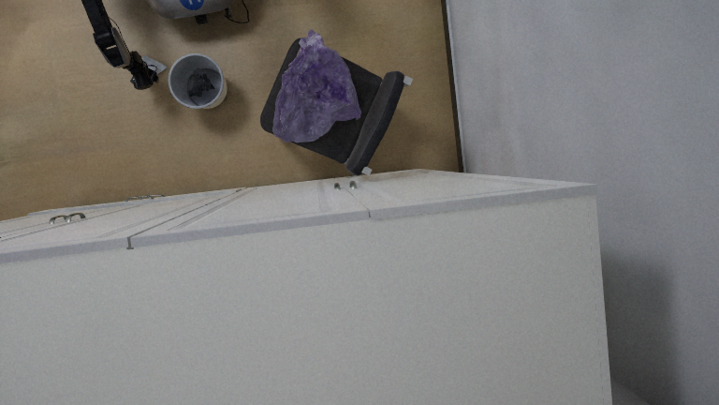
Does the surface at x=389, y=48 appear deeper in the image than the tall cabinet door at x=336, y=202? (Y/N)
Y.

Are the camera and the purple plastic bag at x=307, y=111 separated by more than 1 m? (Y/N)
Y.

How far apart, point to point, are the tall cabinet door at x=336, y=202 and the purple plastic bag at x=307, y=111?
Approx. 1.13 m.

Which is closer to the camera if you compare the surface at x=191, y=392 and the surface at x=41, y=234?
The surface at x=191, y=392.

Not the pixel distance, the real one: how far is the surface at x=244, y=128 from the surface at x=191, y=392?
Approx. 1.88 m.

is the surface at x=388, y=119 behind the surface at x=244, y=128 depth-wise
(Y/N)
N.

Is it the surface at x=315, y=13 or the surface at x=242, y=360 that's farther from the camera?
The surface at x=315, y=13.

